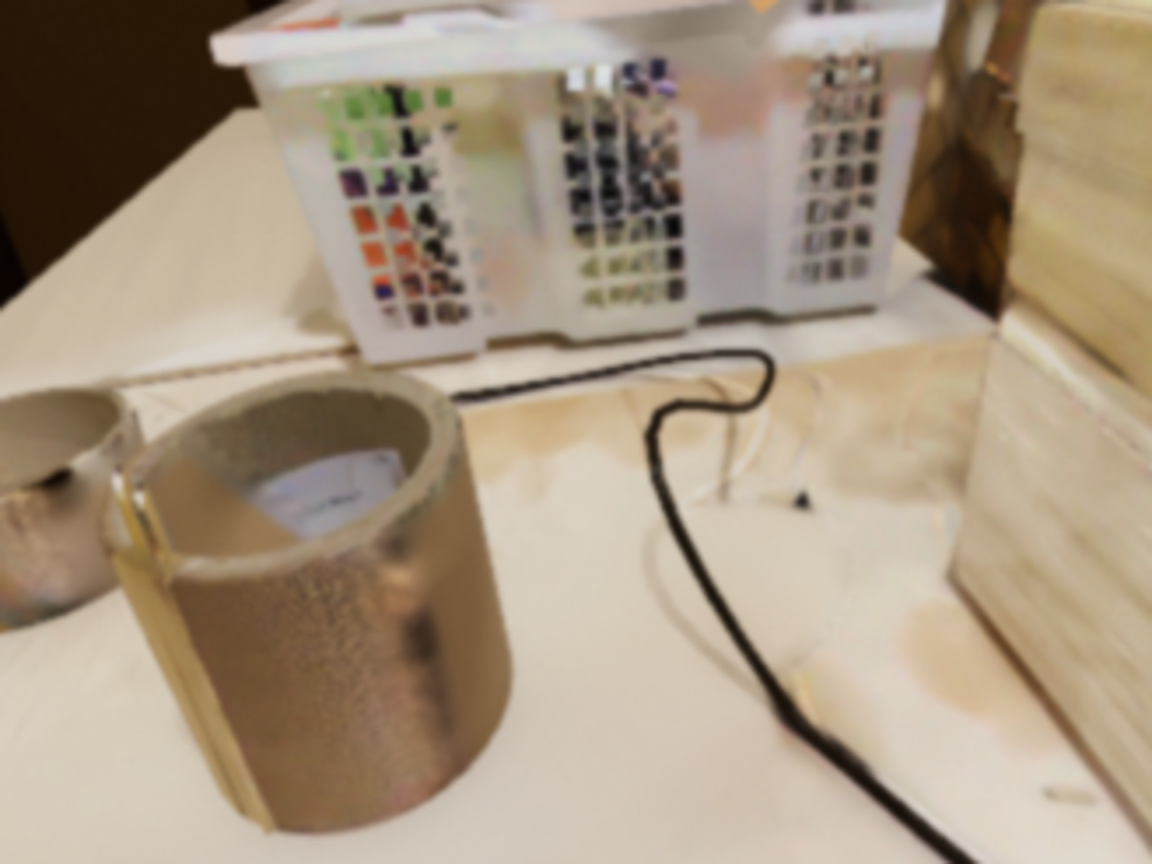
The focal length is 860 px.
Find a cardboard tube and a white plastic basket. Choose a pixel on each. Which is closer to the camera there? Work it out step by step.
Cardboard tube: at (323, 641), depth ≈ 20.6 cm
White plastic basket: at (730, 131), depth ≈ 44.9 cm
Comparison: 20.6 < 44.9
Closer: cardboard tube
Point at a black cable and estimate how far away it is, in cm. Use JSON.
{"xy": [887, 799], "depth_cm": 23.1}
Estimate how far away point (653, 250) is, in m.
0.474
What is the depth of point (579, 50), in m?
0.413
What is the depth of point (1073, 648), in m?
0.246
